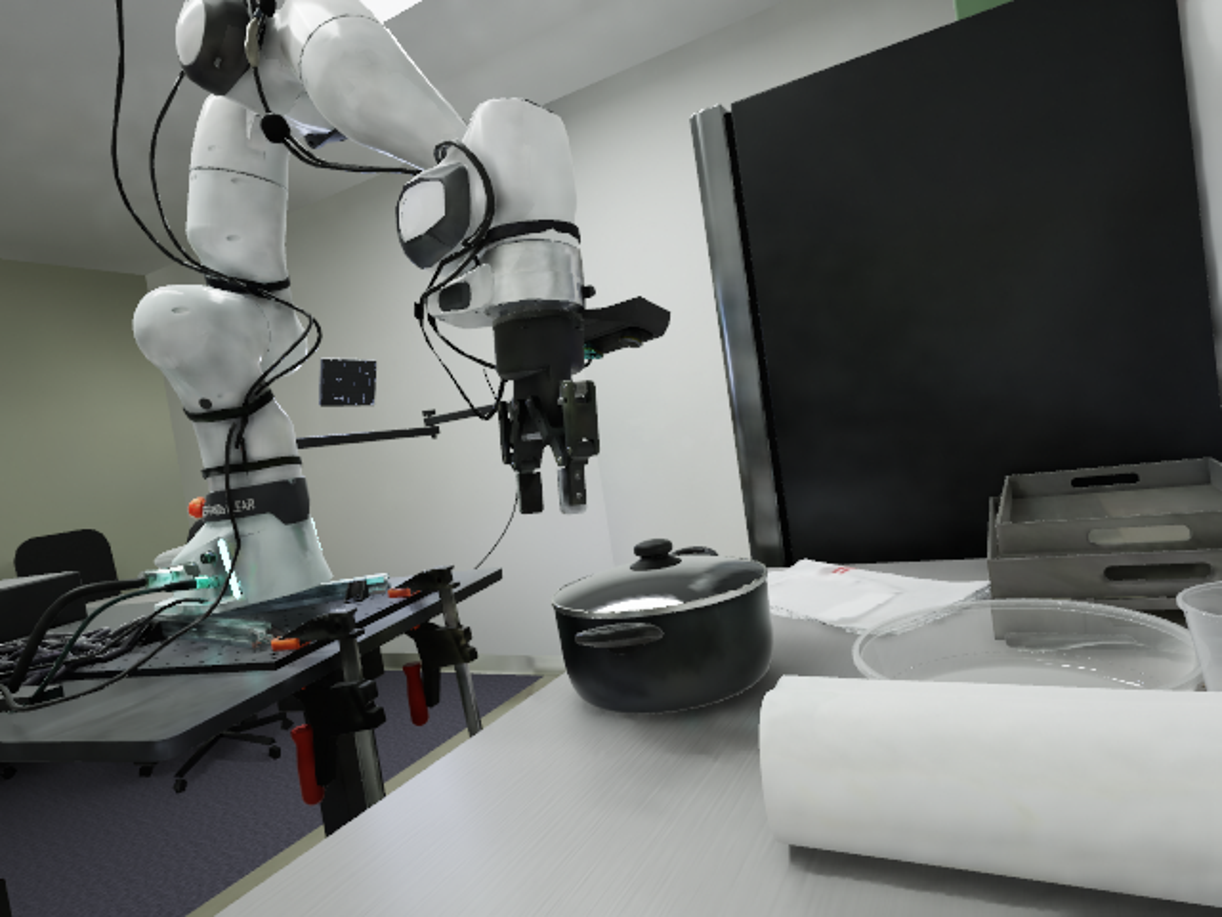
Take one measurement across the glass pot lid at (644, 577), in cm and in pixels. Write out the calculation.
Actual size ≈ 24.3 cm
Edge pixels: (561, 587), (763, 564)
Apparent size = √((763 - 561)² + (587 - 564)²) = 203 px
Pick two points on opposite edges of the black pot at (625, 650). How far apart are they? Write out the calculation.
Actual size ≈ 22.3 cm
Edge pixels: (565, 667), (773, 638)
Apparent size = √((773 - 565)² + (667 - 638)²) = 210 px
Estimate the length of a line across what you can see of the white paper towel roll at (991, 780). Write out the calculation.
Actual size ≈ 10.4 cm
Edge pixels: (988, 872), (995, 683)
Apparent size = √((995 - 988)² + (872 - 683)²) = 189 px
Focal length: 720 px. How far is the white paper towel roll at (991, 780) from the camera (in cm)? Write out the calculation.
Depth = focal length × actual size / apparent size = 720 × 10.4 / 189 = 39.6 cm
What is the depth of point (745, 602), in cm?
73.2
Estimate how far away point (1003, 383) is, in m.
1.155
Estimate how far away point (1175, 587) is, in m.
0.702
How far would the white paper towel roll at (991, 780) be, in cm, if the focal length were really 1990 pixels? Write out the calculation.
Depth = focal length × actual size / apparent size = 1990 × 10.4 / 189 = 109.5 cm
